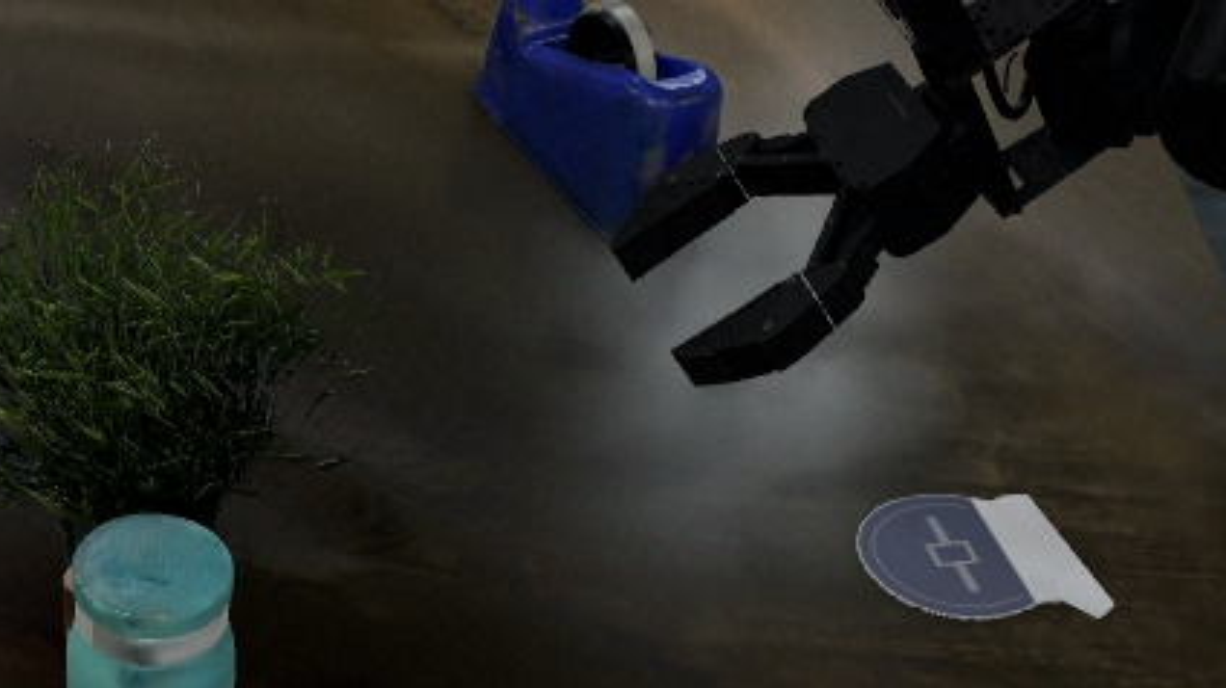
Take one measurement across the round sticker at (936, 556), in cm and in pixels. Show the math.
Actual span ≈ 12.7 cm
Edge pixels: (859, 556), (1074, 556)
Span in pixels = 1074 − 859 = 215 px
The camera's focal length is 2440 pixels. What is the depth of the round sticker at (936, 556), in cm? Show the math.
Depth = focal length × actual span / span in pixels = 2440 × 12.7 / 215 = 144.1 cm
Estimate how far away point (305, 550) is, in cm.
129.9
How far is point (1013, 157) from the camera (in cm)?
125.5
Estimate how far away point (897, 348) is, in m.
1.514
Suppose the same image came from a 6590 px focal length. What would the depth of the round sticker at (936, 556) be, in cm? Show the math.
Depth = focal length × actual span / span in pixels = 6590 × 12.7 / 215 = 389.3 cm
